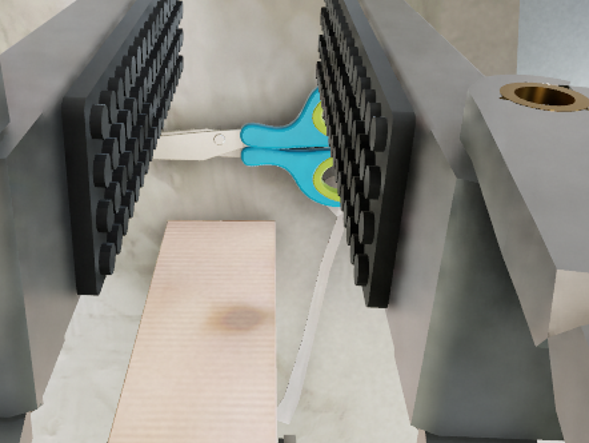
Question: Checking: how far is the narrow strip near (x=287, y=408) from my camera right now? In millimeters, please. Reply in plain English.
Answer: The z-distance from the camera to the narrow strip near (x=287, y=408) is 425 mm.

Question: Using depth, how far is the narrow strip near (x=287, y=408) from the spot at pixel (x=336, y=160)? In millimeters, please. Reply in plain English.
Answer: The narrow strip near (x=287, y=408) and the spot at pixel (x=336, y=160) sit about 351 mm from each other.

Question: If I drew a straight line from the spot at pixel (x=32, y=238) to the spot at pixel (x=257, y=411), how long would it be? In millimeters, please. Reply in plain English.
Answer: From the spot at pixel (x=32, y=238) to the spot at pixel (x=257, y=411) it is 203 mm.

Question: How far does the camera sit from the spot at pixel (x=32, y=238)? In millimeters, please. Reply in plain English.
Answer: As far as I can tell, the spot at pixel (x=32, y=238) is 55 mm from the camera.

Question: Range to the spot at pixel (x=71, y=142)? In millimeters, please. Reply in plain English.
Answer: Relative to the camera, the spot at pixel (x=71, y=142) sits at a depth of 62 mm.

